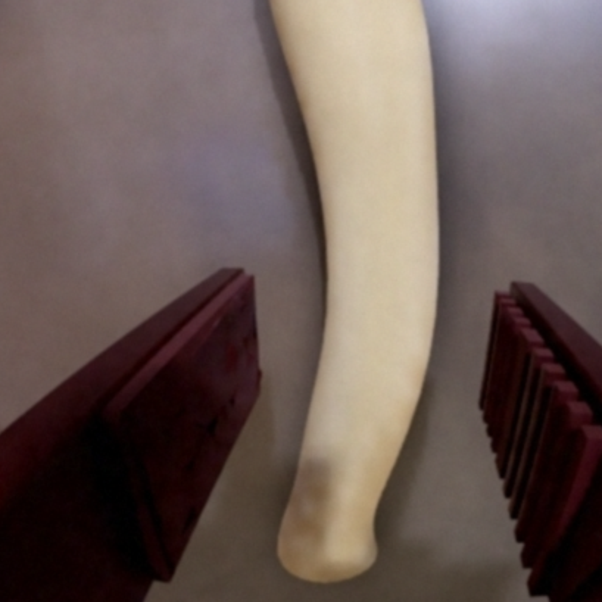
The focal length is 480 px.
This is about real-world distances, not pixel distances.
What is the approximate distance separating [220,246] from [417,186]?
56 millimetres

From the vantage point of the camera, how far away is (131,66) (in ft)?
0.38

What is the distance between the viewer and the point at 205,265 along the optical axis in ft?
0.42

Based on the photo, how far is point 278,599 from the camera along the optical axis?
170 mm

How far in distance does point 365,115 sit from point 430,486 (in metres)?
0.11

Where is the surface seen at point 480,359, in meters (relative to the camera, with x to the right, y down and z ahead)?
(0.048, 0.015, 0.124)

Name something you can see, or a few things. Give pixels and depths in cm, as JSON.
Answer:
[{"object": "pale yellow dough stick", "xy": [359, 142], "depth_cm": 8.9}]

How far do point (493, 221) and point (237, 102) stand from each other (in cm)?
7.0

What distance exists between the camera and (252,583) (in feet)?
0.55

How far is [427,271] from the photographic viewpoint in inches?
3.87

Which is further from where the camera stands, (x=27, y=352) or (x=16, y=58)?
(x=27, y=352)

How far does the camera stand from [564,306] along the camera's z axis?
0.12 meters

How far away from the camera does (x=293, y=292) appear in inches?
4.99

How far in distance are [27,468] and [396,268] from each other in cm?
7.9

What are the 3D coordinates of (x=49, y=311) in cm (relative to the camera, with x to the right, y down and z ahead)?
(-8.1, 0.1, 14.2)

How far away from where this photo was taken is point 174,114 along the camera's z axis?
117mm

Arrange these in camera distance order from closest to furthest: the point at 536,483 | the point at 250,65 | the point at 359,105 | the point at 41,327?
1. the point at 536,483
2. the point at 359,105
3. the point at 250,65
4. the point at 41,327
